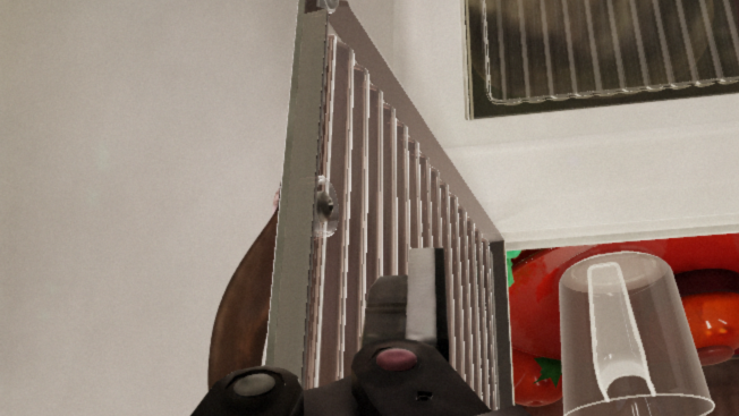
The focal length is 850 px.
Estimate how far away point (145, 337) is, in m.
0.779
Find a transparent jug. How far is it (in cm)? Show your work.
Position in the image: (644, 316)
Edge pixels: (561, 344), (693, 341)
Span in the image = √((693 - 561)² + (344 - 341)²) = 132 px
True span ≈ 7.1 cm
Depth = focal length · true span / span in the image = 850 · 7.1 / 132 = 45.7 cm
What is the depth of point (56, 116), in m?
0.928
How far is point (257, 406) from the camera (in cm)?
10.4
